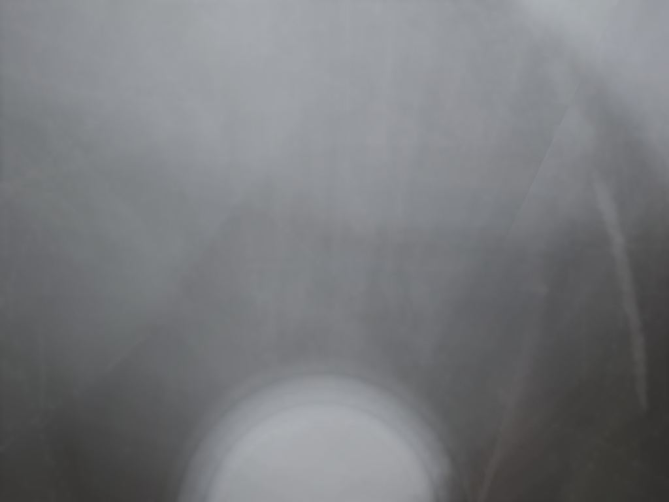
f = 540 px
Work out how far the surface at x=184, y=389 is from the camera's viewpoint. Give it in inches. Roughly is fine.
4 in
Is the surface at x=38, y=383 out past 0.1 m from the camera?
no
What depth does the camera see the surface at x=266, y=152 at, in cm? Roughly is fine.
8 cm
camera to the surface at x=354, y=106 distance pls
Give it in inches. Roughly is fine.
3 in
